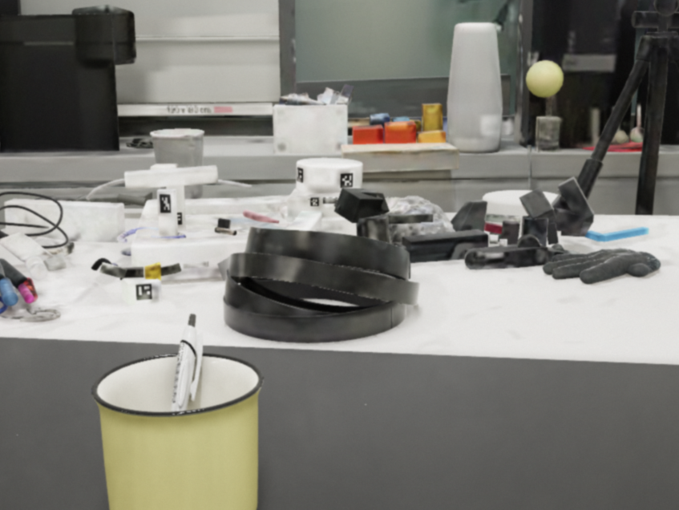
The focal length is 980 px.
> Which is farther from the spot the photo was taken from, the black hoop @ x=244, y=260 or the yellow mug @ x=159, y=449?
The black hoop, I'd say.
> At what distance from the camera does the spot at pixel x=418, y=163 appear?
Its depth is about 1832 mm.
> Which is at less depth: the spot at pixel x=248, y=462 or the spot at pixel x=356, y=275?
The spot at pixel x=248, y=462 is nearer.
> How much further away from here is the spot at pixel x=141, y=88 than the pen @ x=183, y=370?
About 1710 mm further away.
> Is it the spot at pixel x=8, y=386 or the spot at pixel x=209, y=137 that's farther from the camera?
The spot at pixel x=209, y=137, by depth.
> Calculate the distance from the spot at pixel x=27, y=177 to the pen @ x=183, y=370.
Close to 1502 mm.
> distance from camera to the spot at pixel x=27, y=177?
About 1966 mm from the camera.
